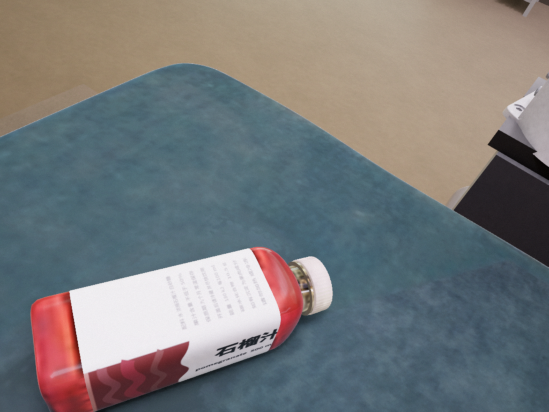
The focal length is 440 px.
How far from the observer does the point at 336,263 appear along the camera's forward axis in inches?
14.68

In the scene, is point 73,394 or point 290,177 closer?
point 73,394

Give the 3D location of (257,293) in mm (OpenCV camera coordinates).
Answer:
(-10, 54, 269)

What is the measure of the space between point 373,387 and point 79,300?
0.662 feet

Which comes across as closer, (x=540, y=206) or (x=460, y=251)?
(x=460, y=251)

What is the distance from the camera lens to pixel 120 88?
468 mm

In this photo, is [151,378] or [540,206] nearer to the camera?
[151,378]

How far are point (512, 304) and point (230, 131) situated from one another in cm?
31.0

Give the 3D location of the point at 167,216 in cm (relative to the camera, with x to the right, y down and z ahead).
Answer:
(-8.9, 0.9, 36.8)

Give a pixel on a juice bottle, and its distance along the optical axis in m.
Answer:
[240,306], 0.262 m

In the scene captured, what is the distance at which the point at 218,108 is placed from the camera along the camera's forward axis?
48.0 centimetres

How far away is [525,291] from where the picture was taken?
1.300 feet

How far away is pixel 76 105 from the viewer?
0.44 m

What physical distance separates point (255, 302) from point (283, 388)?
0.07 meters

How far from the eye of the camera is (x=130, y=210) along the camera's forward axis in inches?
14.35

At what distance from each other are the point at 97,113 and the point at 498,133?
0.46 metres

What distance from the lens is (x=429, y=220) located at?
0.43 m

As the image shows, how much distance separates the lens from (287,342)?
0.32m
